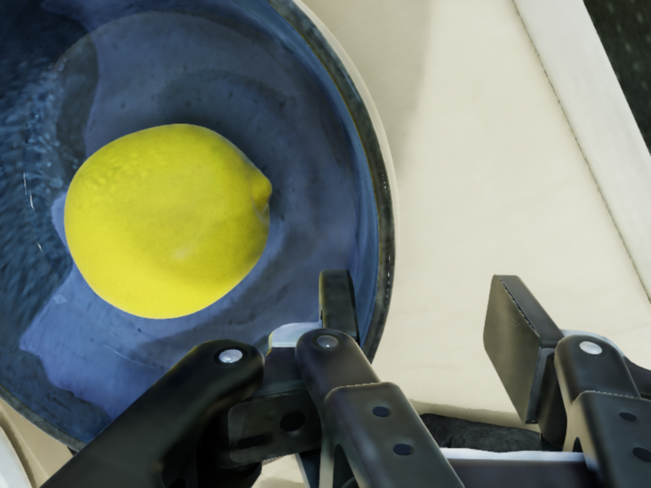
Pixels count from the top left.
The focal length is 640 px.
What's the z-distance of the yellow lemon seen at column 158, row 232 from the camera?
The distance between the lens and the yellow lemon seen at column 158, row 232 is 195 millimeters.
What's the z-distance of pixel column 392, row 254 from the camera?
The distance between the lens and pixel column 392, row 254 is 181 millimeters.
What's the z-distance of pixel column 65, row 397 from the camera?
The distance between the lens and pixel column 65, row 397 is 258 millimeters.
